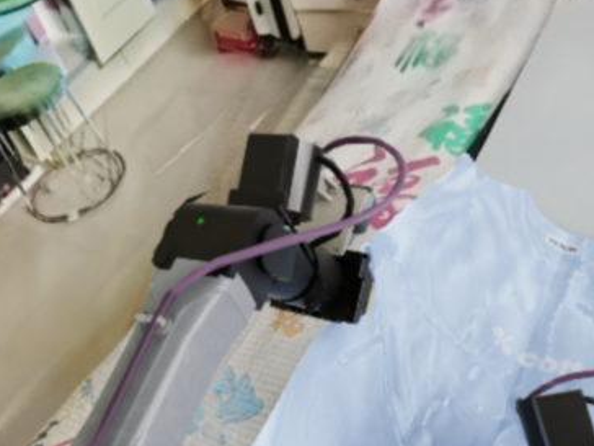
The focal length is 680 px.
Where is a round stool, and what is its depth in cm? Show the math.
Position in the image: (23, 89)
Opposite edges: (8, 168), (87, 118)
Size in the image = √((87 - 8)² + (168 - 118)²) = 93 px
Actual size ≈ 29.8 cm
Distance from the camera = focal length × actual size / size in the image = 680 × 29.8 / 93 = 217.9 cm
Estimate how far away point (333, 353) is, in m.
0.717
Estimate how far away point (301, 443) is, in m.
0.683
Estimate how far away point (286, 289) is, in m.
0.549
